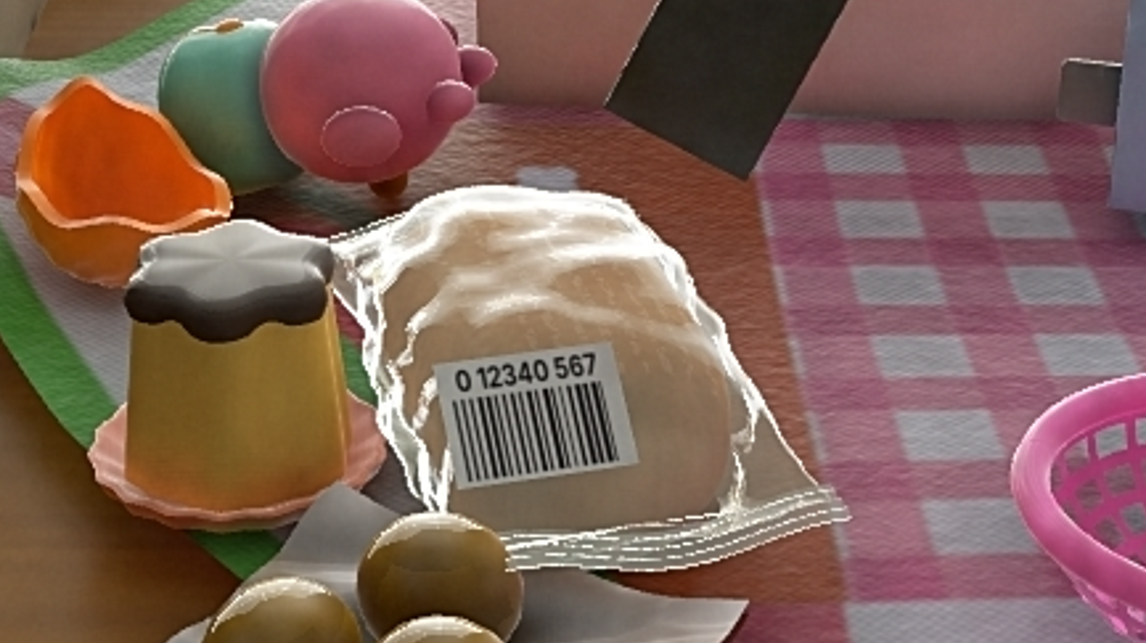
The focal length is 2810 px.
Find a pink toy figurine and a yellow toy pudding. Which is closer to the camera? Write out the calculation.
Pink toy figurine: at (385, 80), depth ≈ 52.0 cm
Yellow toy pudding: at (210, 459), depth ≈ 42.9 cm
Depths: 42.9 < 52.0
Closer to the camera: yellow toy pudding
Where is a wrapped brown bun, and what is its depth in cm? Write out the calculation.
Pixel: (578, 324)
Endpoints: (391, 441), (724, 328)
Size in pixels = √((724 - 391)² + (441 - 328)²) = 352 px
Real size ≈ 5.5 cm
Depth = focal length × real size / size in pixels = 2810 × 5.5 / 352 = 43.9 cm
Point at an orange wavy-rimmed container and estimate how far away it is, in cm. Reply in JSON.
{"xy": [125, 189], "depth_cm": 53.1}
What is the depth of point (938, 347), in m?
0.49
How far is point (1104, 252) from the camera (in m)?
0.53
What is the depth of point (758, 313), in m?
0.51
